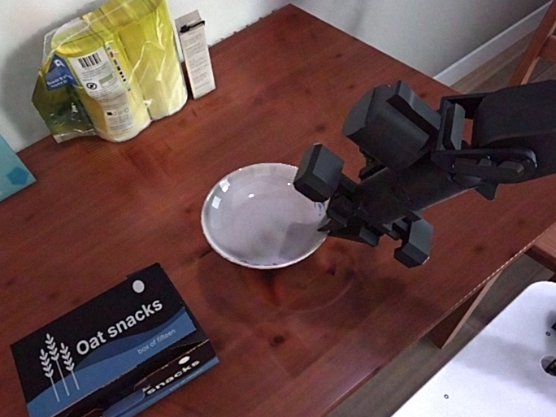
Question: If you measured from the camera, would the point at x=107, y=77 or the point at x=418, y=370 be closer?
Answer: point at x=107, y=77

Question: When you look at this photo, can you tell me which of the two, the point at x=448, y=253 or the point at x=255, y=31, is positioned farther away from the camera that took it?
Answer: point at x=255, y=31

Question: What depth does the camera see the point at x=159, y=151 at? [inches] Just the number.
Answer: 33.7

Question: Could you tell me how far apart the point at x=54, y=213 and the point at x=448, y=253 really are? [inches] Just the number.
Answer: 26.9

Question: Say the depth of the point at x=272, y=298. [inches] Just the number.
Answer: 25.6

